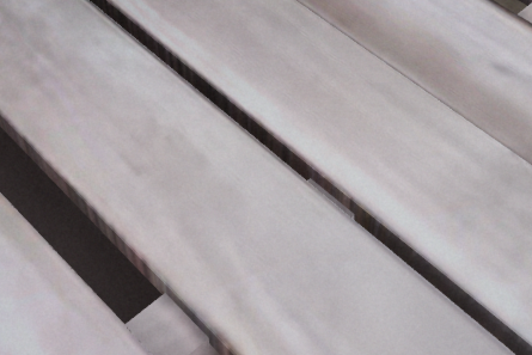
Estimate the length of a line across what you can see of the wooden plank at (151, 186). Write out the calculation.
Actual span: about 7.5 cm
Edges: (108, 239), (218, 107)
Span in the image = sqrt((218 - 108)^2 + (239 - 107)^2) = 172 px
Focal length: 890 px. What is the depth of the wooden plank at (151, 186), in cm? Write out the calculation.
Depth = focal length * actual span / span in the image = 890 * 7.5 / 172 = 38.8 cm
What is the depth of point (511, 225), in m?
0.355
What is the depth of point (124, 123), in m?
0.387
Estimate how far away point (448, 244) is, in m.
0.348
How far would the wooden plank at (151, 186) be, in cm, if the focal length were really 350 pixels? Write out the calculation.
Depth = focal length * actual span / span in the image = 350 * 7.5 / 172 = 15.3 cm
